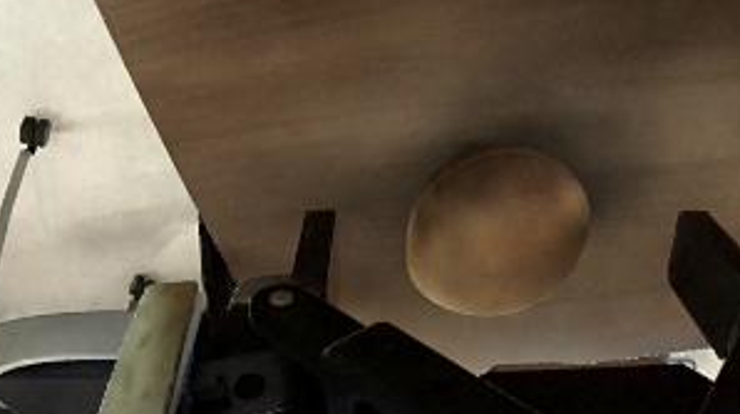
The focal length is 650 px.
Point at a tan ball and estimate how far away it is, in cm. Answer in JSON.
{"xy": [505, 229], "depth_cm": 15.8}
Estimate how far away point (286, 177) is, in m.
0.185
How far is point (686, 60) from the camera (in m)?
0.152
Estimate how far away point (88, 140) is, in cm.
105.8
